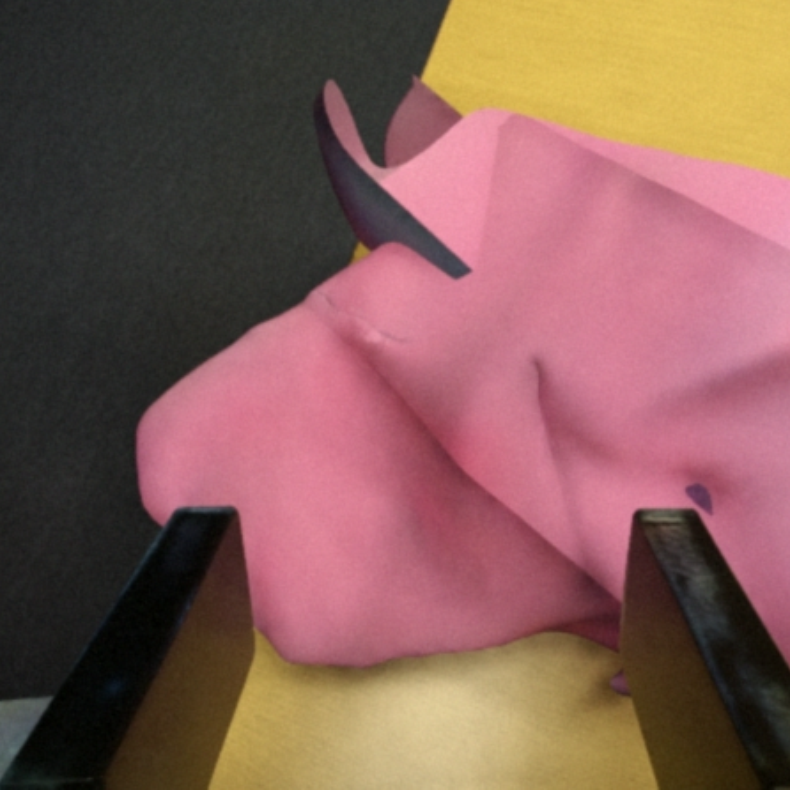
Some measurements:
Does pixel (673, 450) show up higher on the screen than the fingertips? yes
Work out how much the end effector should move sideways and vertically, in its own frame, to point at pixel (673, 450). right 0.051 m; down 0.019 m
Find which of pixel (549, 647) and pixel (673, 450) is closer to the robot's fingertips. pixel (673, 450)
